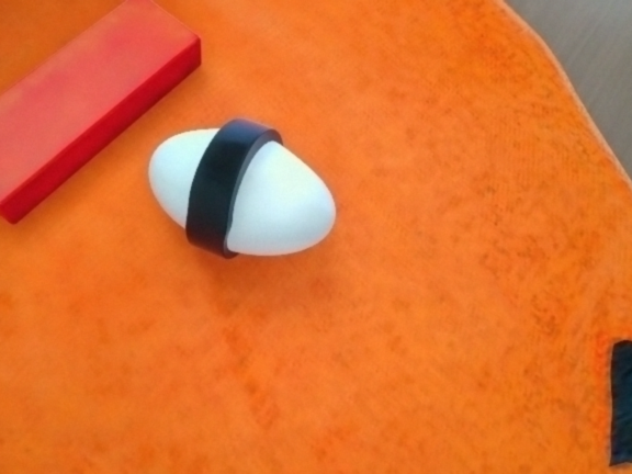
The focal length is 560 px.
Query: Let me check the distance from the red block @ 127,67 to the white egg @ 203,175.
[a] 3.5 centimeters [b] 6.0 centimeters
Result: b
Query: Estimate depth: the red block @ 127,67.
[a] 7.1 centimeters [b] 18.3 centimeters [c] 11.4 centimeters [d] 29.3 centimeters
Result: b
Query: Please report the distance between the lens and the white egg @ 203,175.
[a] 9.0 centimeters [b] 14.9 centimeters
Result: b
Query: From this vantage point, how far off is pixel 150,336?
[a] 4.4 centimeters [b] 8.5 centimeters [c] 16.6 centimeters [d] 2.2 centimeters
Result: c
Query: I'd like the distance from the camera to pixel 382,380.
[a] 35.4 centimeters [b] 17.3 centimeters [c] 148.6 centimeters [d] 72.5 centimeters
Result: b
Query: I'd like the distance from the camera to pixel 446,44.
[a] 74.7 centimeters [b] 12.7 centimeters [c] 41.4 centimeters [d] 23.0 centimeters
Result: d
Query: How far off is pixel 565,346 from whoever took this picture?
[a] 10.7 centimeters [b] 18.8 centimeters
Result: b
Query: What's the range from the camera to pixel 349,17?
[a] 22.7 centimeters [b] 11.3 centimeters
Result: a
